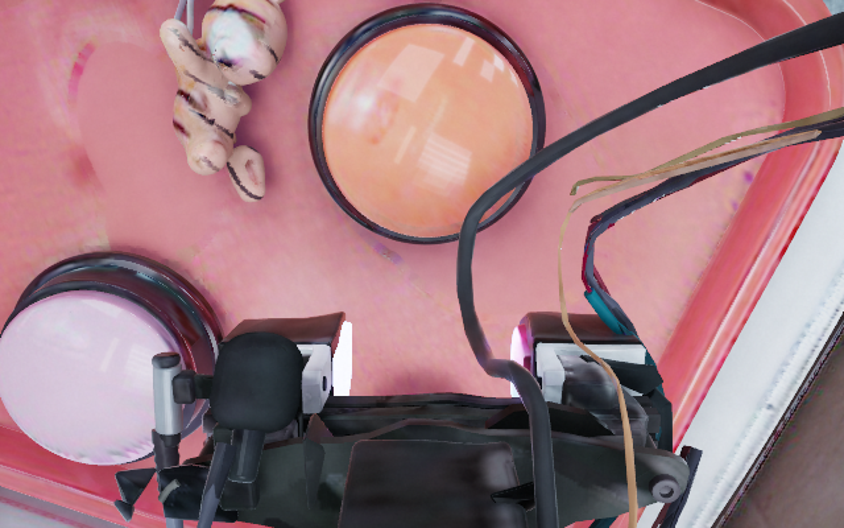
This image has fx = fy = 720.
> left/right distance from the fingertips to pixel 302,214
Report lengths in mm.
50 left
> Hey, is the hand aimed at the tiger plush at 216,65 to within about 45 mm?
No.
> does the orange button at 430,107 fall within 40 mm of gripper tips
No.
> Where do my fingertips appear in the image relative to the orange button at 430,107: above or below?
Below.
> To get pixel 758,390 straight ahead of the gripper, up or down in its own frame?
down
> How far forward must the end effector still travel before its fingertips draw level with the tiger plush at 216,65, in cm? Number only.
6.0
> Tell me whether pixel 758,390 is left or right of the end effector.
right
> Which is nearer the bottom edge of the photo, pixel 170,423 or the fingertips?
Pixel 170,423.
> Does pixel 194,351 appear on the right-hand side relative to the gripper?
No.
